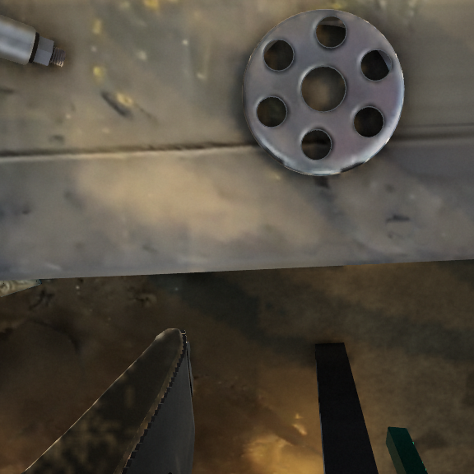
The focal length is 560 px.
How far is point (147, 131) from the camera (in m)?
0.375
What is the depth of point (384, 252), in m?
0.380
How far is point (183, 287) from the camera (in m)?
0.961
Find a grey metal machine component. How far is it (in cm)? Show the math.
Pixel: (17, 35)
Edges: (10, 60), (22, 23)
Apparent size = √((22 - 10)² + (60 - 23)²) = 39 px
Physical size ≈ 2.4 cm
Distance from the camera = focal length · physical size / apparent size = 560 · 2.4 / 39 = 34.5 cm
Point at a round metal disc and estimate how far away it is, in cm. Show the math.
Pixel: (346, 56)
Edges: (322, 9), (322, 175)
Apparent size = 175 - 9 = 166 px
Physical size ≈ 9.9 cm
Distance from the camera = focal length · physical size / apparent size = 560 · 9.9 / 166 = 33.4 cm
